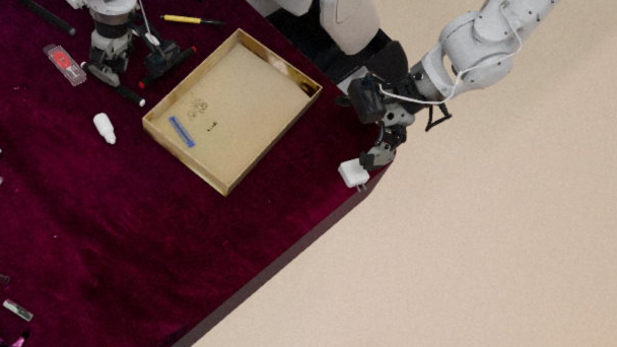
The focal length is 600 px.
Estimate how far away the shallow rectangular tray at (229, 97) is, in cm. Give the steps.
Actual span ~ 22.1 cm
Opposite edges: (192, 71), (272, 146)
Span in the image = sqrt((272 - 192)**2 + (146 - 71)**2) = 110 px
Distance = focal length * actual span / span in the image = 600 * 22.1 / 110 = 120.5 cm
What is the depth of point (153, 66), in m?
1.02
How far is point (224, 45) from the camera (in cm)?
122.4
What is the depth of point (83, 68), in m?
1.17
